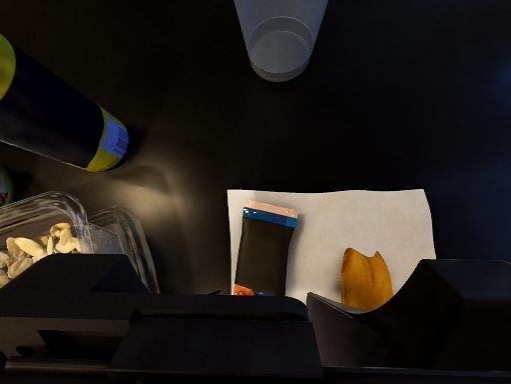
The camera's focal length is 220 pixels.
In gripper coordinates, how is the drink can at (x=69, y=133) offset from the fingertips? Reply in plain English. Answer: Seen from the gripper's frame, the fingertips reach the drink can at (x=69, y=133) by moving 0.138 metres left, 0.101 metres up and 0.045 metres forward.
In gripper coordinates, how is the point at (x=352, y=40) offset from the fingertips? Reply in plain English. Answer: Seen from the gripper's frame, the fingertips reach the point at (x=352, y=40) by moving 0.088 metres right, 0.176 metres up and 0.161 metres forward.
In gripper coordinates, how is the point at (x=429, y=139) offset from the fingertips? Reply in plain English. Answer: Seen from the gripper's frame, the fingertips reach the point at (x=429, y=139) by moving 0.147 metres right, 0.090 metres up and 0.095 metres forward.
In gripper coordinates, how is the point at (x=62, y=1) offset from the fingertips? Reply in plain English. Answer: Seen from the gripper's frame, the fingertips reach the point at (x=62, y=1) by moving 0.251 metres left, 0.231 metres up and 0.226 metres forward.
